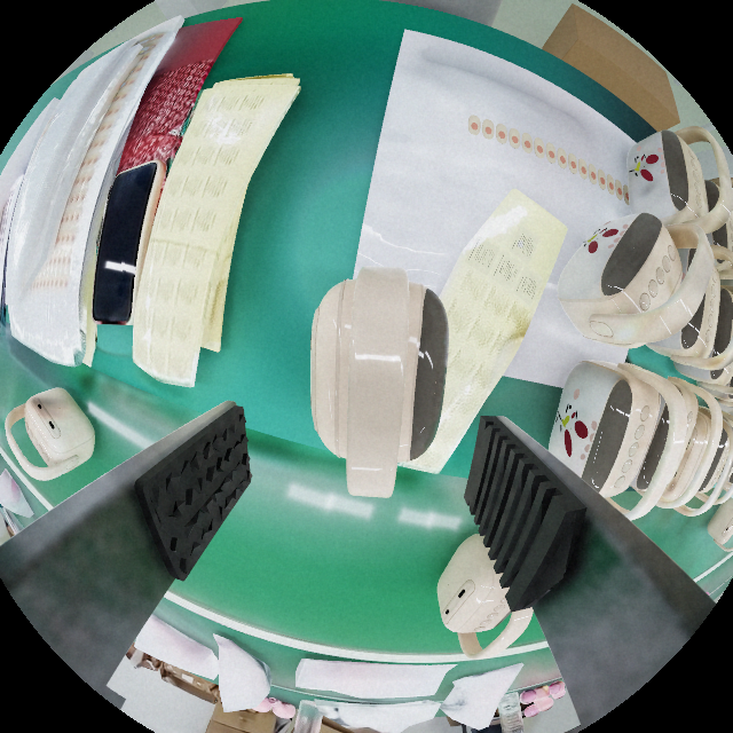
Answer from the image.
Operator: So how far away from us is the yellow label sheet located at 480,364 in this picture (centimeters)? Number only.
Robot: 21.4
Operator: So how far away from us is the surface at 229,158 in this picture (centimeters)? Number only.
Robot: 16.7
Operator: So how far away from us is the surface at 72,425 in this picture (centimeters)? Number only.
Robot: 21.8
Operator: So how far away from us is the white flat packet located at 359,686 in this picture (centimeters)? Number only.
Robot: 30.6
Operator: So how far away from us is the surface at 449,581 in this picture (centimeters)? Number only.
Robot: 22.6
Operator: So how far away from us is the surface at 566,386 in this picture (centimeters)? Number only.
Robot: 20.1
